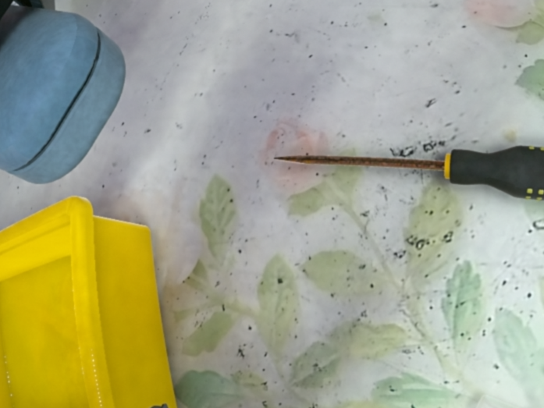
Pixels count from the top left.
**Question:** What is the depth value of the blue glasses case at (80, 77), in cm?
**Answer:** 13.0

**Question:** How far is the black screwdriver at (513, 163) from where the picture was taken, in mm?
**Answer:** 195

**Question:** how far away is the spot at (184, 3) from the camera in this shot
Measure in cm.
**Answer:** 34.7

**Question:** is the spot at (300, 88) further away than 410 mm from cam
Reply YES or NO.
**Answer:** NO

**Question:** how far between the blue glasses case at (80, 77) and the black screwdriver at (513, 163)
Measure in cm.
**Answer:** 18.7

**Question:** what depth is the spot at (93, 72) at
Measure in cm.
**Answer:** 13.4

